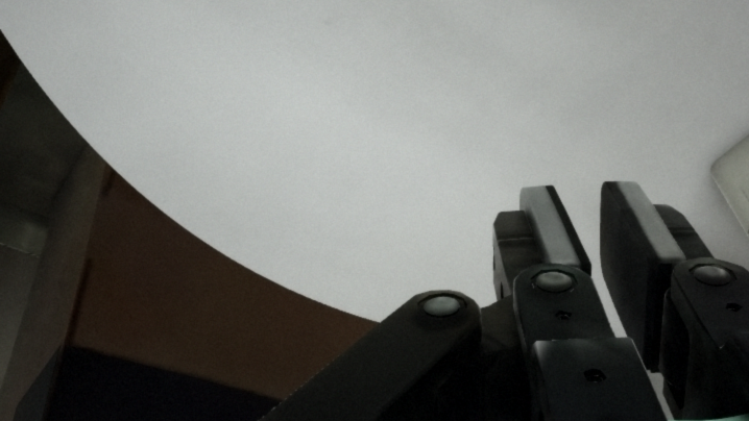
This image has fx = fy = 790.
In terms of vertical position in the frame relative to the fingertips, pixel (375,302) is further down.
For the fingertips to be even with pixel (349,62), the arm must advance 333 mm.
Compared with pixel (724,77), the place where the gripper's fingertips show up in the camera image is lower.
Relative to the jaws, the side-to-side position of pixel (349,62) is 64 mm to the left.
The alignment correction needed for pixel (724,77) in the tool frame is 186 mm to the right and 62 mm down.
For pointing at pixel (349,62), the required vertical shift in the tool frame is down.
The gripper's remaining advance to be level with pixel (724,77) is 365 mm.
